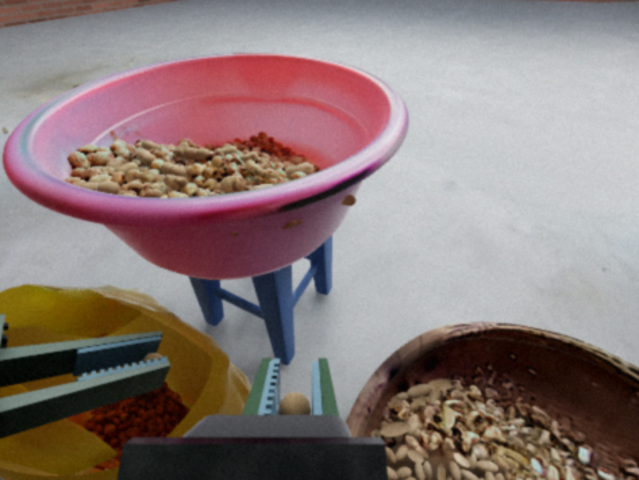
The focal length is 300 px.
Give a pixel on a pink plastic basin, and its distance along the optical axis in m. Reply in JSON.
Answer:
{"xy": [303, 106], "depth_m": 0.473}

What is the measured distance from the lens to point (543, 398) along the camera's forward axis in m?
0.51

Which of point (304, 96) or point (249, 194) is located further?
point (304, 96)

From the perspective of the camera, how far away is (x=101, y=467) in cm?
39.6

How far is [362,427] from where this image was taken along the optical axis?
15.77 inches

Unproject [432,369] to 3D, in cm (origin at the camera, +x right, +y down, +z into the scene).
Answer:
(17.7, 20.2, 51.0)

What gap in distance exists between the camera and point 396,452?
17.16 inches

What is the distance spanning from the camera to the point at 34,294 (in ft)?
1.12

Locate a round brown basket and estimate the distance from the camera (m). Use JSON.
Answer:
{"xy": [601, 406], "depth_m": 0.479}

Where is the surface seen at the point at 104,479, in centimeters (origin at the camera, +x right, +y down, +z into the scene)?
(-16.0, 17.2, 22.6)

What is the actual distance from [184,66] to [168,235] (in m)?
0.34

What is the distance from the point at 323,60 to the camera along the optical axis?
430 mm

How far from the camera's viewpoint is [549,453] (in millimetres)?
456

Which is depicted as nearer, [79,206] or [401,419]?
[79,206]

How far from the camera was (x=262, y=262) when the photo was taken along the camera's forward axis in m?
0.30

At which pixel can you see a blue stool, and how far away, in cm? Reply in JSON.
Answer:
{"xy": [211, 295], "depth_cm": 53.8}

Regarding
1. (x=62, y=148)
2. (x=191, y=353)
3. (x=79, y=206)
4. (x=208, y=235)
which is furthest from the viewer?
(x=191, y=353)

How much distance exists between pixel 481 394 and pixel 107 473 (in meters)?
0.49

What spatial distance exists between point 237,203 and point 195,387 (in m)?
0.36

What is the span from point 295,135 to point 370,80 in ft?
0.57
